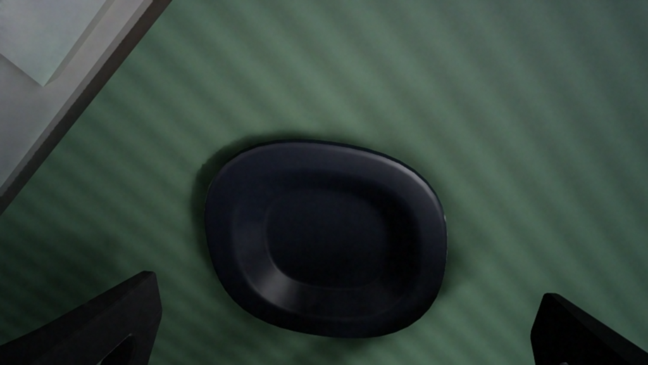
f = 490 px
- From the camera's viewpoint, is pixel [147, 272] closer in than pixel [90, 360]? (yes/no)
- No
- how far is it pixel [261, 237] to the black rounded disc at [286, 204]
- 13 mm
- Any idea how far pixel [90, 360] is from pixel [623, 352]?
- 93 mm
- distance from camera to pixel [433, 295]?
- 131 mm
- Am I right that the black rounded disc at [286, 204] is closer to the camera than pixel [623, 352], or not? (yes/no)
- No
